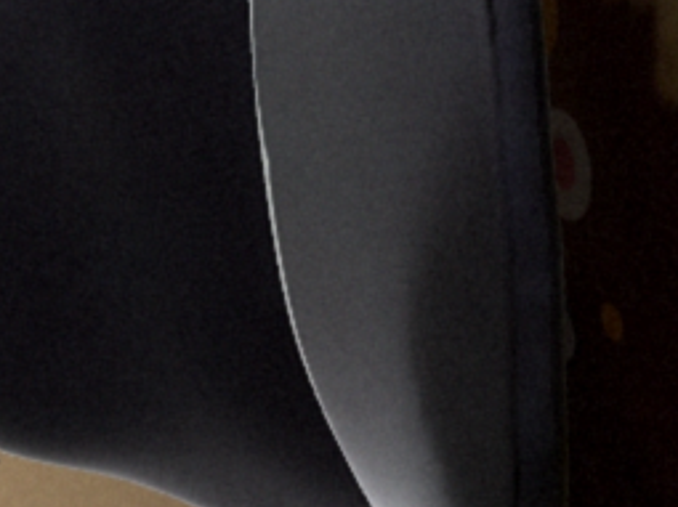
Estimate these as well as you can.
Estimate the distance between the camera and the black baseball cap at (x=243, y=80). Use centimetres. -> ~14.8 cm
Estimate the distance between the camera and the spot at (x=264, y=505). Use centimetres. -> ~20.1 cm
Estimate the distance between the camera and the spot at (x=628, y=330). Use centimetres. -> ~17.3 cm
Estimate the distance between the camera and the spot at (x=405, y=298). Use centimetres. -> ~9.4 cm
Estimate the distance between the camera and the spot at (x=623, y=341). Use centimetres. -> ~17.5 cm
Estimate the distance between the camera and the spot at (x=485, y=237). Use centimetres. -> ~7.3 cm
